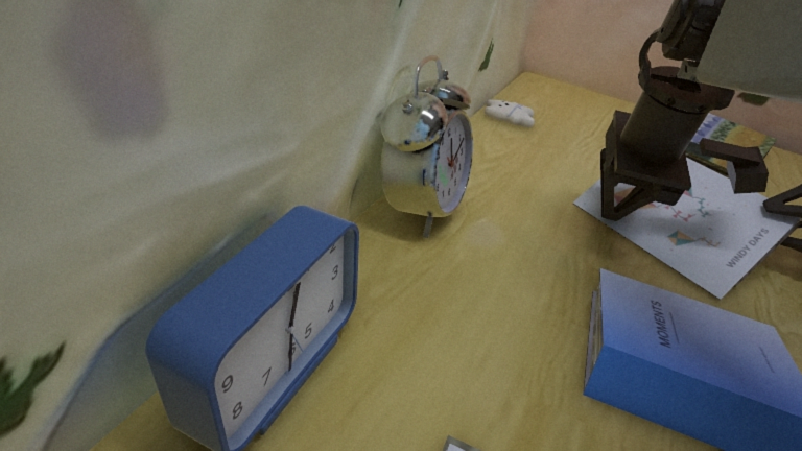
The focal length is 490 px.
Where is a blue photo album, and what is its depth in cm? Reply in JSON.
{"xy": [741, 402], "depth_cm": 33.4}
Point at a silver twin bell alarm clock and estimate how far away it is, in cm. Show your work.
Position in the image: (430, 164)
Opposite edges: (427, 56), (427, 237)
Size in the image = 237 - 56 = 181 px
True size ~ 16.9 cm
Distance = focal length * true size / size in the image = 490 * 16.9 / 181 = 45.8 cm
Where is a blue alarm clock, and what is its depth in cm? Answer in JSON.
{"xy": [227, 338], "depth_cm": 23.7}
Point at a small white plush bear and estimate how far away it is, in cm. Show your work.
Position in the image: (512, 110)
Opposite edges: (486, 104), (534, 120)
Size in the image = sqrt((534 - 486)**2 + (120 - 104)**2) = 51 px
True size ~ 7.8 cm
Distance = focal length * true size / size in the image = 490 * 7.8 / 51 = 74.9 cm
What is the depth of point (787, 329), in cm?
45.0
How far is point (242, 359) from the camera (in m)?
0.270
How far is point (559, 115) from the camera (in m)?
0.769
